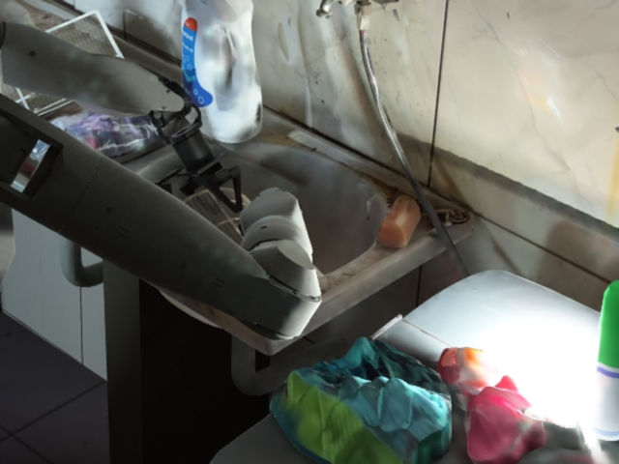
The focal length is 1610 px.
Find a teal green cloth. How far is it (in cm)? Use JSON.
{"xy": [351, 398], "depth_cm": 218.9}
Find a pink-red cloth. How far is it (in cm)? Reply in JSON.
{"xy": [494, 419], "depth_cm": 218.1}
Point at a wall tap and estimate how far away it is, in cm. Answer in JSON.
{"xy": [360, 12], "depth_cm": 266.8}
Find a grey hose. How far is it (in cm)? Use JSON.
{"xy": [369, 74], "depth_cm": 271.2}
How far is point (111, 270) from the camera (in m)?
2.968
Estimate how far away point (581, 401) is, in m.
2.261
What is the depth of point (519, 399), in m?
2.205
